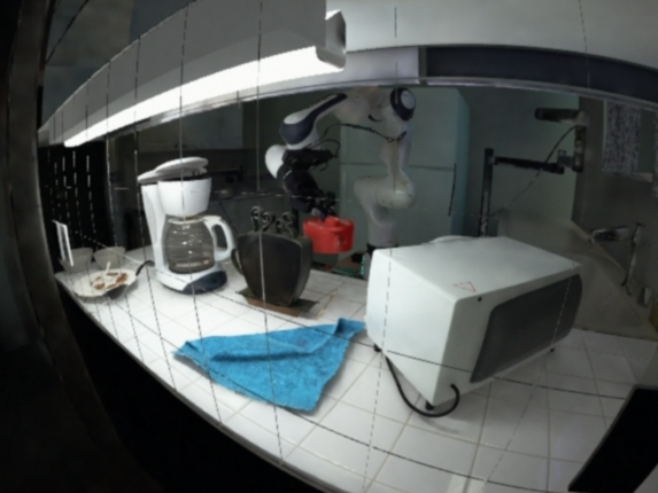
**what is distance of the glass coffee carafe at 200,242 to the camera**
Roughly 80.9cm from the viewpoint.

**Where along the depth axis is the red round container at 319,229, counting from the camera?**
It's about 72.1cm away.

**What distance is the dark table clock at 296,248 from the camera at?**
66.8cm from the camera.

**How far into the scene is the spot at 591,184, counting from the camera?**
Around 159.0cm.

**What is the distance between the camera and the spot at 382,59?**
43.9cm or so.

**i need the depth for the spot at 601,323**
Roughly 59.8cm from the viewpoint.

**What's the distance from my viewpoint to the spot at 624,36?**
18.8cm from the camera.

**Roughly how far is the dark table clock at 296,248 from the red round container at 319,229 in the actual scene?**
They're about 8.1cm apart.

